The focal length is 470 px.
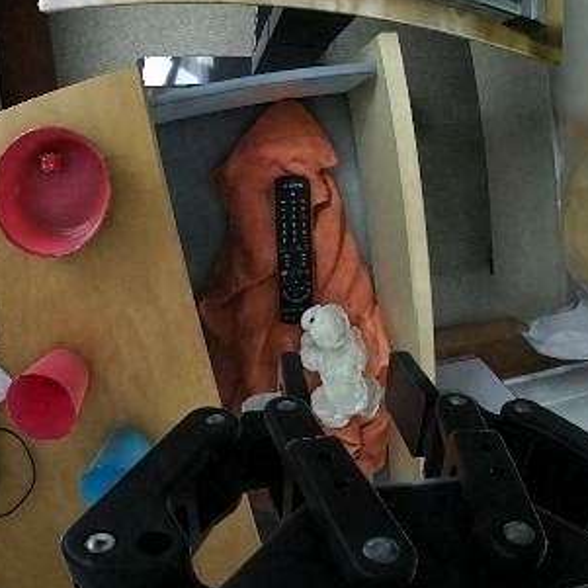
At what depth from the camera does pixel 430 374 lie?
584mm

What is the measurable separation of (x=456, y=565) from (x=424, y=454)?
6.3 cm

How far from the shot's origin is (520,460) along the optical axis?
0.116 m

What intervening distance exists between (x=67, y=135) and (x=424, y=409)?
406mm

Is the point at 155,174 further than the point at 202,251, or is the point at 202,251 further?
the point at 202,251

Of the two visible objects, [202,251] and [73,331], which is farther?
[202,251]

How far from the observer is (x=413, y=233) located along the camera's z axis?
534mm

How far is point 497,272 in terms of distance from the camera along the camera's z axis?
1.175m

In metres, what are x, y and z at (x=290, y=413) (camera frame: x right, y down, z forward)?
(-0.001, 0.029, 0.115)

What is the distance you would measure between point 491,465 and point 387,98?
497mm

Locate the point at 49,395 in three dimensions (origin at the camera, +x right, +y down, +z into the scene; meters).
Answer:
(-0.270, 0.107, 0.466)

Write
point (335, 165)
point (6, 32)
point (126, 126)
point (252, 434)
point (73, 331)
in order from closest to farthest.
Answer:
1. point (252, 434)
2. point (126, 126)
3. point (73, 331)
4. point (335, 165)
5. point (6, 32)

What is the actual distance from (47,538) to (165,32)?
111.6cm

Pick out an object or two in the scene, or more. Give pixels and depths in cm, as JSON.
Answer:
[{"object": "black remote control", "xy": [292, 211], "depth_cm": 65.1}, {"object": "drawer", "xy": [372, 159], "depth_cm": 61.8}, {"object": "white plush toy", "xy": [333, 407], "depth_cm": 65.7}, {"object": "red cup", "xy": [32, 393], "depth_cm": 44.1}, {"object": "red bowl", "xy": [40, 217], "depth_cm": 42.5}]

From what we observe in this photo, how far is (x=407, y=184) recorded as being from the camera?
20.41 inches

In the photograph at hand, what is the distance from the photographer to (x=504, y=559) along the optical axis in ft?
0.208

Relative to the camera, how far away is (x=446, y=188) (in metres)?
1.227

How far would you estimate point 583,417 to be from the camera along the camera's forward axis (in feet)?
3.924
